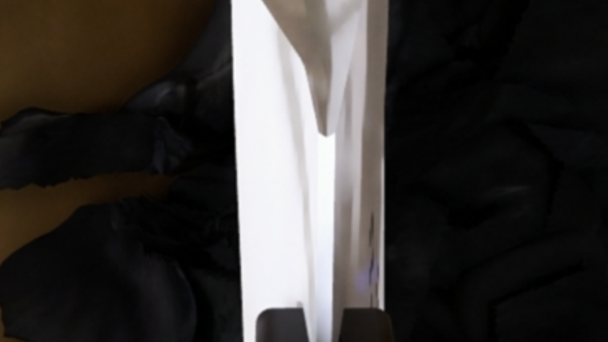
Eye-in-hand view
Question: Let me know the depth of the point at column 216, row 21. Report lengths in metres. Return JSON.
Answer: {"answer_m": 0.548}

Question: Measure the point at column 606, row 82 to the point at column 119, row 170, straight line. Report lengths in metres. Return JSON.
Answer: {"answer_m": 0.194}

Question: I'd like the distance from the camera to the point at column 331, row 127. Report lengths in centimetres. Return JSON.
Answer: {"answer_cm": 12.8}

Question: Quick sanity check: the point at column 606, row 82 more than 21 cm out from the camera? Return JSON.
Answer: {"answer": true}

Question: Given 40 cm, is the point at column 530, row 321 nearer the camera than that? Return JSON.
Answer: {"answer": false}

